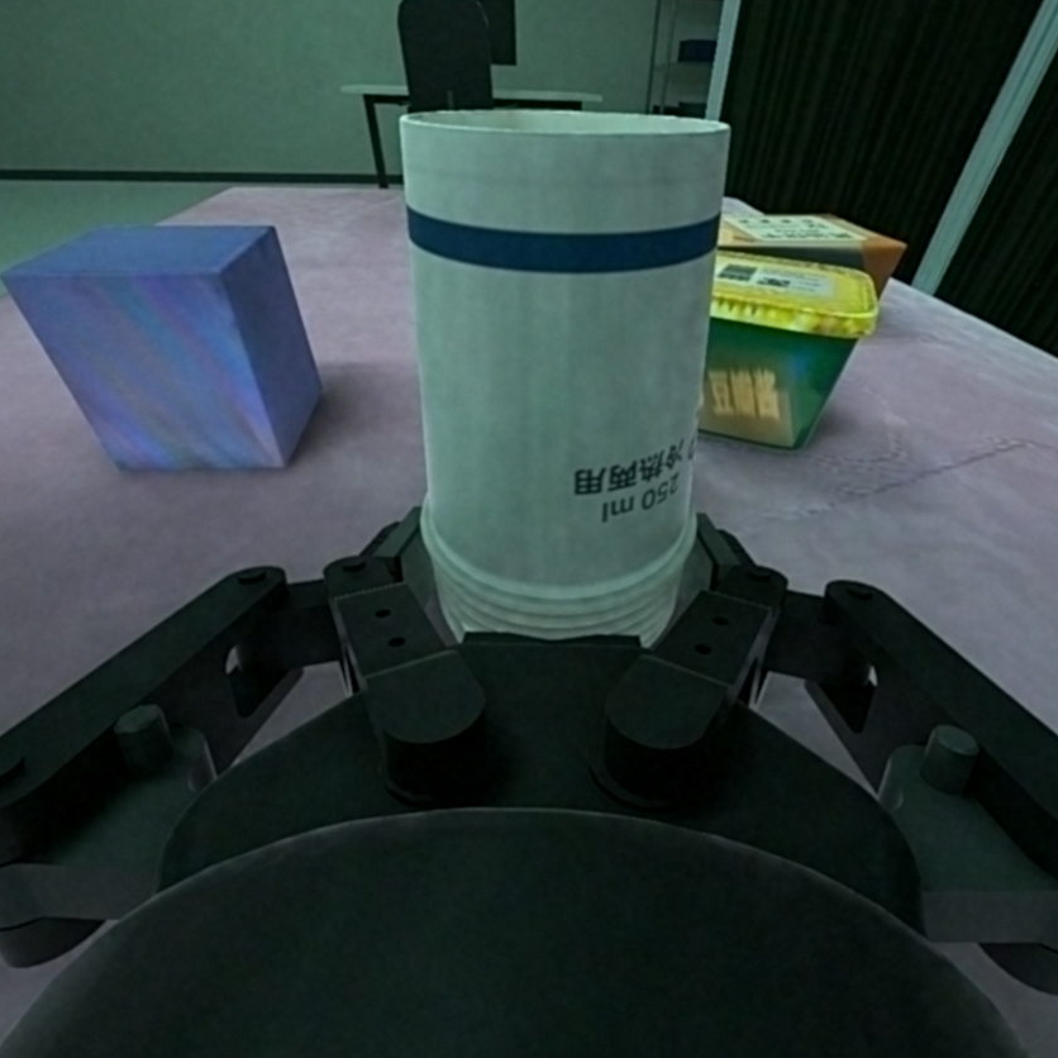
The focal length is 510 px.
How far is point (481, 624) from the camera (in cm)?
12.5
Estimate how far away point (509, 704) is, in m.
0.072
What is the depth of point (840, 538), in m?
0.192
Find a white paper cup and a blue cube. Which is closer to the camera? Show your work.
White paper cup: at (606, 373), depth ≈ 8.3 cm
Blue cube: at (181, 358), depth ≈ 18.3 cm
Comparison: 8.3 < 18.3
Closer: white paper cup
